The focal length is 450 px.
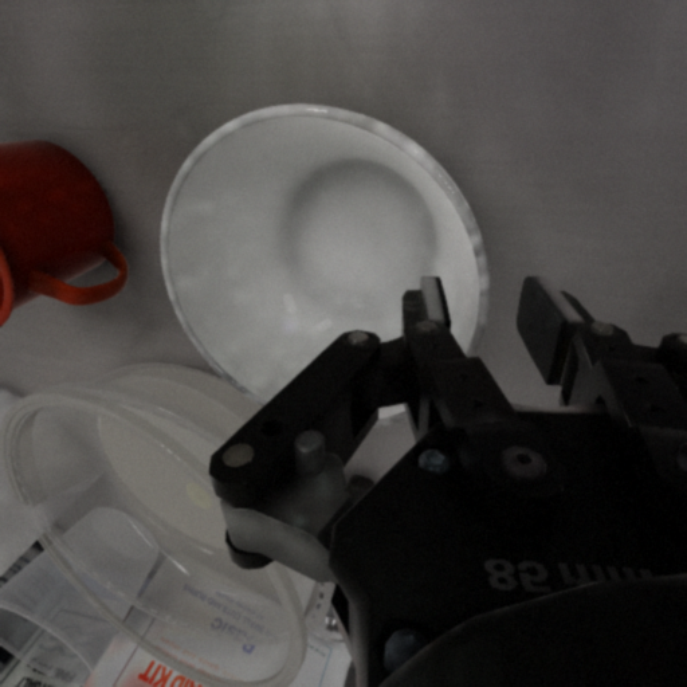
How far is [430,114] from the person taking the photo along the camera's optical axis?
0.651 ft

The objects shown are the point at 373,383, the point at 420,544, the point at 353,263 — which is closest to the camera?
the point at 420,544

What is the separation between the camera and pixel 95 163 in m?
0.259

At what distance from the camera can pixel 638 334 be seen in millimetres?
220

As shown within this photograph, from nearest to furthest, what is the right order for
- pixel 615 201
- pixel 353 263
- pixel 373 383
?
pixel 373 383 → pixel 615 201 → pixel 353 263

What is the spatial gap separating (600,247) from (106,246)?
266mm

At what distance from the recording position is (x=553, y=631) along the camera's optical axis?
0.123 feet

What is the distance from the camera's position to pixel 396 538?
0.227 ft

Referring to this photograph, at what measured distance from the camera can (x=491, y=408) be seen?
3.36 inches

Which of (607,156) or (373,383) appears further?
(607,156)

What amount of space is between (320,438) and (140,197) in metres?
0.233

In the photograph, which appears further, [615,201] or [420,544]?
[615,201]

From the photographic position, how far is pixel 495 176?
20.3 cm

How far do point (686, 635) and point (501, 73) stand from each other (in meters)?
0.203

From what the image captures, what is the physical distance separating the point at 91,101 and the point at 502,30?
8.12 inches

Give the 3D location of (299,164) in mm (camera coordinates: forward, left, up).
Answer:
(205, 20, 81)

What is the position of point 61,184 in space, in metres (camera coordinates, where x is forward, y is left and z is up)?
(0.241, 0.150, 0.085)

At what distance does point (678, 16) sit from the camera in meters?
0.161

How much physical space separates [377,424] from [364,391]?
80 mm

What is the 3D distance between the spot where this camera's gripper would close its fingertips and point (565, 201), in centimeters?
7.6

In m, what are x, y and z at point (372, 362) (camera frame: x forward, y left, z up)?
(0.114, -0.007, -0.005)

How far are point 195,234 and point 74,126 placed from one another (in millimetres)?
128

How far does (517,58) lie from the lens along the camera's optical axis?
180mm

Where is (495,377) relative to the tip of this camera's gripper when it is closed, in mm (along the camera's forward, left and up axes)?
(89, -37, -35)

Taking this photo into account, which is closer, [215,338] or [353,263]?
[215,338]

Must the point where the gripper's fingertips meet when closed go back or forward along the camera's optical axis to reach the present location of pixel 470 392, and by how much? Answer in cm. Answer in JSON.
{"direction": "back", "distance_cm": 7.5}

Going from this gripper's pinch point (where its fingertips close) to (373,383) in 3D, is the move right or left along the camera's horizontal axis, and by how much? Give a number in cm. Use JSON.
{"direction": "left", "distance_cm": 4.1}
